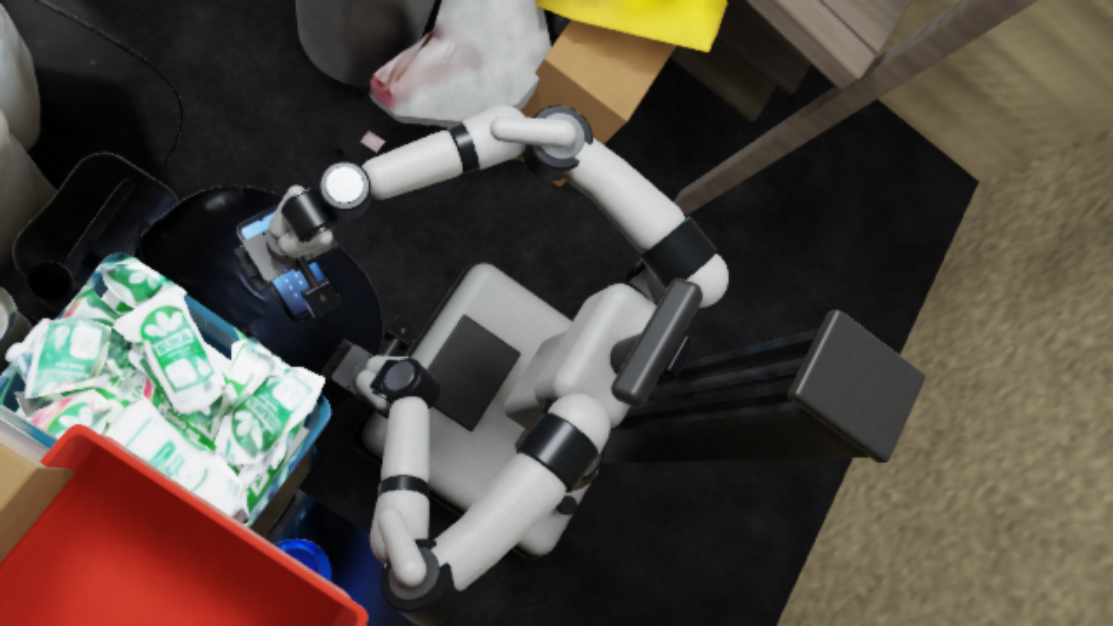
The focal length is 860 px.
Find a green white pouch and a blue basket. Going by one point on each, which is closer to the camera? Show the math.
Green white pouch: at (59, 343), depth ≈ 103.7 cm
Blue basket: at (320, 421), depth ≈ 114.4 cm
Depths: 103.7 < 114.4
Answer: green white pouch
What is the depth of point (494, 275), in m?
1.866
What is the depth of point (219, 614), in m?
0.964
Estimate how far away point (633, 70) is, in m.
1.781
